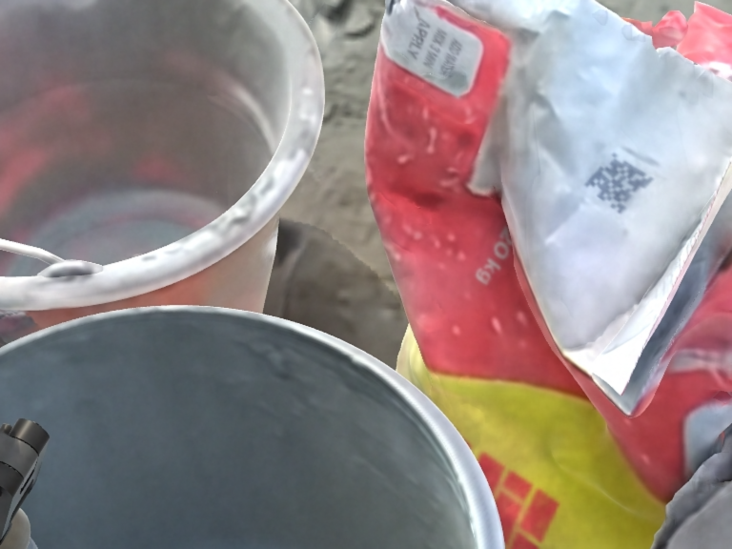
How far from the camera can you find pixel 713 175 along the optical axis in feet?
3.382

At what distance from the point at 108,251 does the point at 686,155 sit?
2.292ft

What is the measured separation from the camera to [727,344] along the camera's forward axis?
102.3 cm

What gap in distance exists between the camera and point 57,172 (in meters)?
1.633

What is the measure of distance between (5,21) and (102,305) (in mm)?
242

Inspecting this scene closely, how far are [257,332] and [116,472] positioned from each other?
0.145 m

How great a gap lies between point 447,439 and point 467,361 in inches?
2.21

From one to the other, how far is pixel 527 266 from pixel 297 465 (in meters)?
0.226

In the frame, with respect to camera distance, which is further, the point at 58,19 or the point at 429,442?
the point at 58,19

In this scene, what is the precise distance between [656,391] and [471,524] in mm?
103

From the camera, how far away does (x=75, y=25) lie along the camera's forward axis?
1.564 metres

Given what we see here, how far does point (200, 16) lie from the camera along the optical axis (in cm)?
153.8

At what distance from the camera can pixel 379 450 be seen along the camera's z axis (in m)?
1.170

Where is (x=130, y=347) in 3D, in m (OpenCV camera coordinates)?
(-0.113, 0.035, 1.163)

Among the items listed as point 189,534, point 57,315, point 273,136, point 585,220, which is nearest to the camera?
point 585,220

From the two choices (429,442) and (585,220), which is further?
(429,442)

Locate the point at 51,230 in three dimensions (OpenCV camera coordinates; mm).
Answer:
(-214, -30, 1652)

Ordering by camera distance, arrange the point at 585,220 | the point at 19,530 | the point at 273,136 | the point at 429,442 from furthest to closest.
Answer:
the point at 273,136 > the point at 429,442 > the point at 585,220 > the point at 19,530

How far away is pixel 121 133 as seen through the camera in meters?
1.624

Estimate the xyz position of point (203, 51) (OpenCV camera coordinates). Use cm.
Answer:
(-10.4, -14.3, 155.6)

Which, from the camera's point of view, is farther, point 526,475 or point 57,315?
point 57,315

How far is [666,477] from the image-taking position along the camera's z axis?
110.3 centimetres

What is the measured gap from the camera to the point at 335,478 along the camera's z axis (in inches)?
48.29
